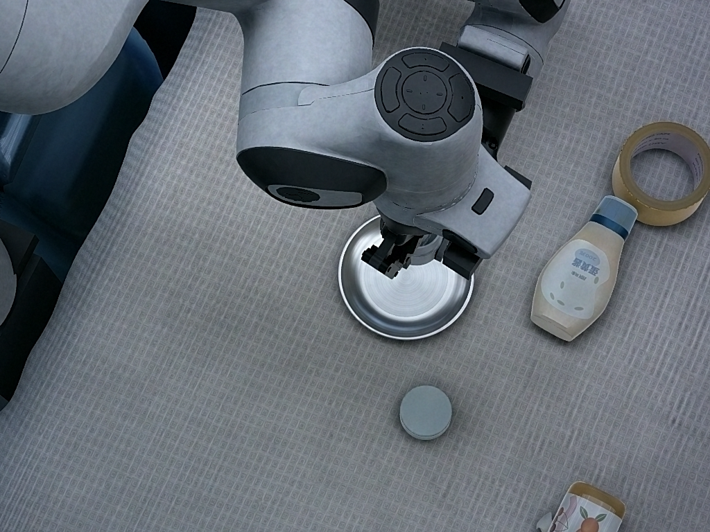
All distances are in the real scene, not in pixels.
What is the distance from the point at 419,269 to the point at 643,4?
0.383m

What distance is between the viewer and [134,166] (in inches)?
65.79

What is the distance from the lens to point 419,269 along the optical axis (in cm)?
163.2

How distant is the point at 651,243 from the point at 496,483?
29.8cm

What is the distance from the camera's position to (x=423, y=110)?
1090 mm

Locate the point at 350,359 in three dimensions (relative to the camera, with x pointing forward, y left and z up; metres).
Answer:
(1.610, 0.005, -0.095)

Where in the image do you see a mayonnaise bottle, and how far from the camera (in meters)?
[566,294], 1.577 meters

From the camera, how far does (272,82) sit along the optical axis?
3.725 feet

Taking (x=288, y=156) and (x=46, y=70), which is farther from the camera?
(x=288, y=156)

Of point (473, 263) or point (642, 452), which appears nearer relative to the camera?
point (473, 263)

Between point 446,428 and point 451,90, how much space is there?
1.841ft

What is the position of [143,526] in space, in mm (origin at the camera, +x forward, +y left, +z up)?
(1570, 209, -257)

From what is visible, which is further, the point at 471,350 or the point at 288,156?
the point at 471,350

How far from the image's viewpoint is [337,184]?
1.132 meters

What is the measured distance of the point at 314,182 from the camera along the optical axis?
1131mm

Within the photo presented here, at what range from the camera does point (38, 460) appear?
5.214 ft

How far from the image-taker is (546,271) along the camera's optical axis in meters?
1.592

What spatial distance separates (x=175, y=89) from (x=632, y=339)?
54.7 centimetres

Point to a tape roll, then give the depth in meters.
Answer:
[692,150], 1.625 meters
